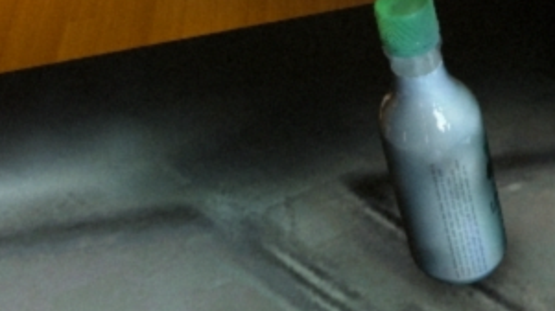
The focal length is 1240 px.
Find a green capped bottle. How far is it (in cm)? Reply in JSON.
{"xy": [443, 245], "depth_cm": 59.8}
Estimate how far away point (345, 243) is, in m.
0.663
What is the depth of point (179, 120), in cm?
78.9
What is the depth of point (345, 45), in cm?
79.6
